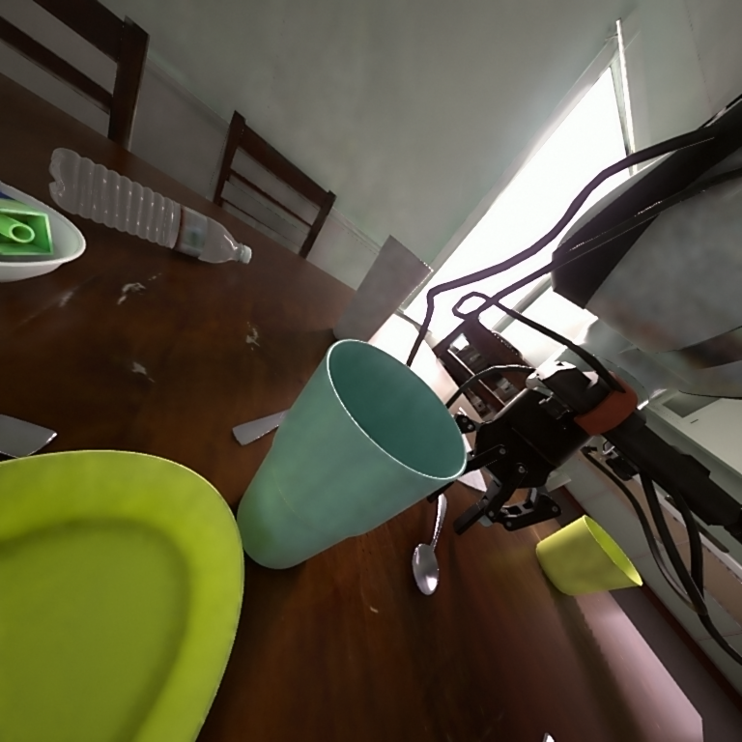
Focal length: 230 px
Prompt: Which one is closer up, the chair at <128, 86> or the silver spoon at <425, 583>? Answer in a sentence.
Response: When the chair at <128, 86> and the silver spoon at <425, 583> are compared by distance to the camera, the closer is the silver spoon.

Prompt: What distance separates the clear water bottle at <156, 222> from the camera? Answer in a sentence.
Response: The distance between the camera and the clear water bottle at <156, 222> comes out to 29.0 cm.

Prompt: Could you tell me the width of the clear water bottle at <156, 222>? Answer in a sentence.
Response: Width-wise, the clear water bottle at <156, 222> comes in at 5.9 cm.

